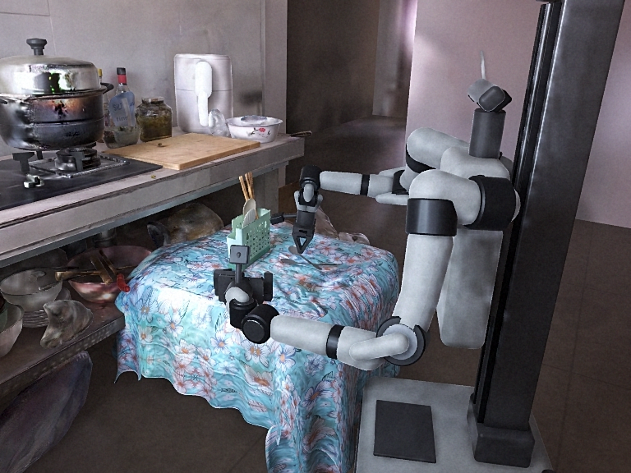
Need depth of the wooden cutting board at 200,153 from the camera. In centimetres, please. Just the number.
171
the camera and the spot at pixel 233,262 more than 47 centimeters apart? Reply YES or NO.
YES.
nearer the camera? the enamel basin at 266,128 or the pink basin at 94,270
pink basin
